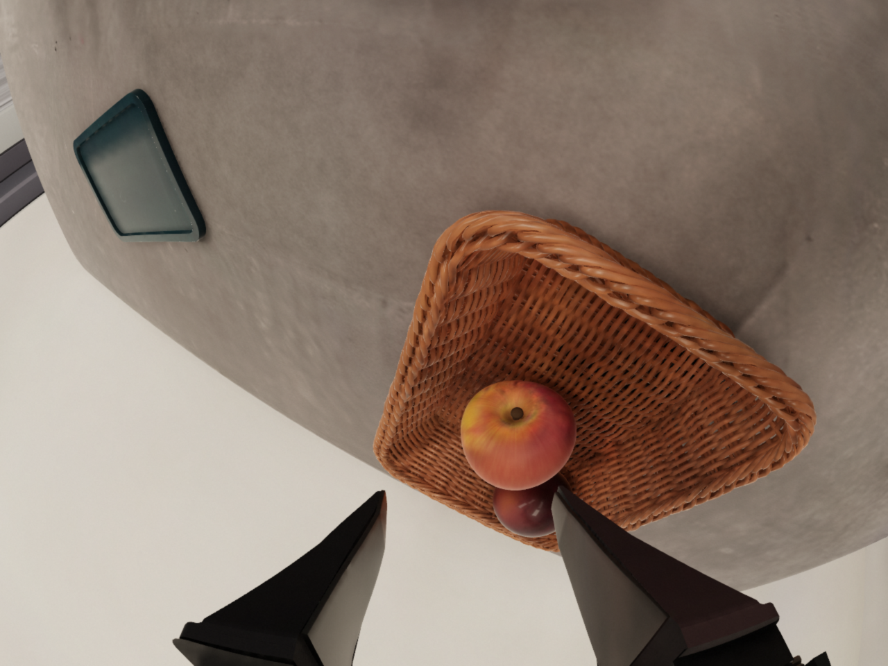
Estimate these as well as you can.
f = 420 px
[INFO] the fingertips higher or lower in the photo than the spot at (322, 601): higher
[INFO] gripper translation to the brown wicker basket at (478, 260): 0.6 cm right / 6.3 cm up / 7.5 cm forward
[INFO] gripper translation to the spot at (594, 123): 5.6 cm right / 12.6 cm up / 7.9 cm forward
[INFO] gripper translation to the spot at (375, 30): 4.2 cm left / 17.5 cm up / 10.8 cm forward
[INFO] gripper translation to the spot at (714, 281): 12.6 cm right / 5.8 cm up / 7.3 cm forward
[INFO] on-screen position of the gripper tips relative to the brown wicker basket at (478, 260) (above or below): below
